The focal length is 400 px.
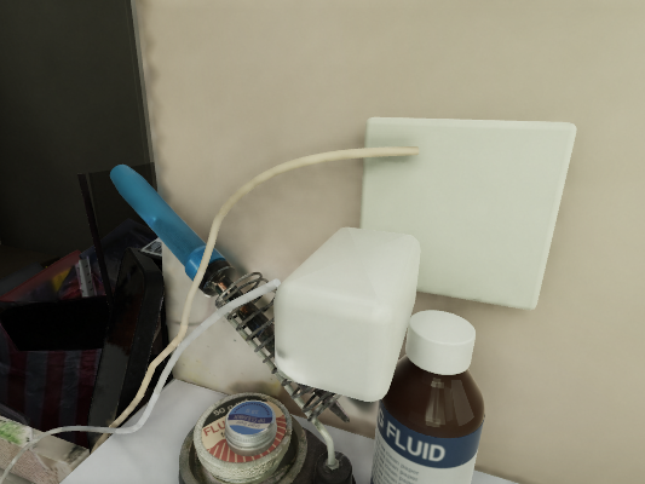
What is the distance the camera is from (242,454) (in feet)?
0.677

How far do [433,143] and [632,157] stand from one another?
77 mm

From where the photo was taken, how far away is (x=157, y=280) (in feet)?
0.873

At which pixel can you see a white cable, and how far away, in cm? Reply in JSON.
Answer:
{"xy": [188, 340], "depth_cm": 17.6}

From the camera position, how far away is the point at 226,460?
20.5 cm

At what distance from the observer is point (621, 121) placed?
161mm

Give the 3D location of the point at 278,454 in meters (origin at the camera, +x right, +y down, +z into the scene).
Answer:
(-0.023, 0.114, 0.211)

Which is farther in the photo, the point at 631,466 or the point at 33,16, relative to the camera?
the point at 33,16

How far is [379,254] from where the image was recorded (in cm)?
16.0

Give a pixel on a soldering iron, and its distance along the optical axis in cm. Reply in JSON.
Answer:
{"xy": [171, 224], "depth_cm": 23.2}

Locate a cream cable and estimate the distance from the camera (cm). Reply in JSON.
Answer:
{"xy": [370, 150], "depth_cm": 17.0}

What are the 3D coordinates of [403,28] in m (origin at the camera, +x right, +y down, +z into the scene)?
(0.036, -0.094, 0.176)

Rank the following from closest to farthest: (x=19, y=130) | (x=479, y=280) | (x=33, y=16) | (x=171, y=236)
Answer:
(x=479, y=280) < (x=171, y=236) < (x=33, y=16) < (x=19, y=130)

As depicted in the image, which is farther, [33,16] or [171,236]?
[33,16]

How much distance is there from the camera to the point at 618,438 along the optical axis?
0.657ft

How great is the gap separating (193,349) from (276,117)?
0.176 meters

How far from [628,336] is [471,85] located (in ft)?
0.441

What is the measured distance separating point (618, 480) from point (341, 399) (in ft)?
0.485

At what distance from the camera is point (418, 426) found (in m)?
0.162

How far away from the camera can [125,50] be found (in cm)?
118.4
